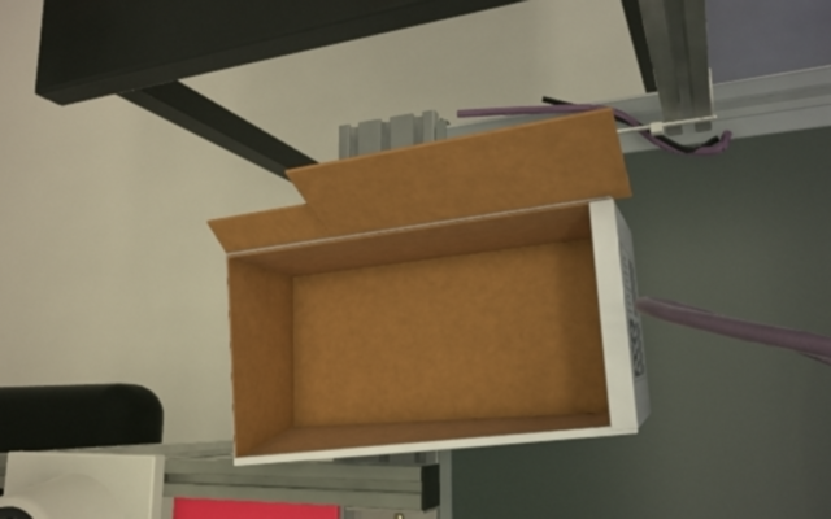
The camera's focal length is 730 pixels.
the carton physical width	19.4 centimetres
